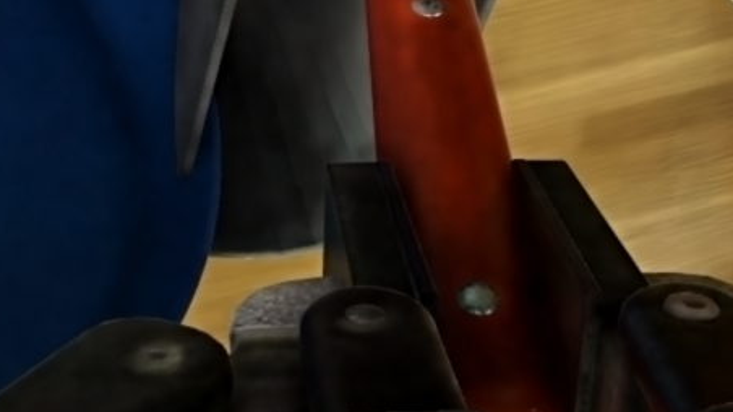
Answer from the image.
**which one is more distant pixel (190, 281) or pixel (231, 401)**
Farther: pixel (190, 281)

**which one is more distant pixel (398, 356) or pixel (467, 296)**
Farther: pixel (467, 296)

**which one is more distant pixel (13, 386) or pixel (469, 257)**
Farther: pixel (469, 257)

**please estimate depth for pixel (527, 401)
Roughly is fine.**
Roughly 0.14 m from the viewpoint.

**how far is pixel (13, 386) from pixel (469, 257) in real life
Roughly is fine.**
Around 0.06 m.

